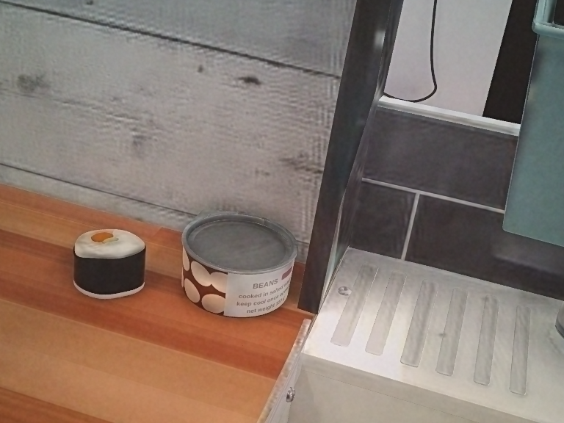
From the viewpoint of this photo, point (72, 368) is 405mm away.
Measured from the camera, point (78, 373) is 402mm away.
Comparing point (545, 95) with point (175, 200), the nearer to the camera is point (545, 95).
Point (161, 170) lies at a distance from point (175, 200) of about 21mm.
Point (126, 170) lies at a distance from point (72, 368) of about 150mm.
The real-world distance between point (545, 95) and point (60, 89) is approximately 275mm.
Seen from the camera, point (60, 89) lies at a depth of 506mm.
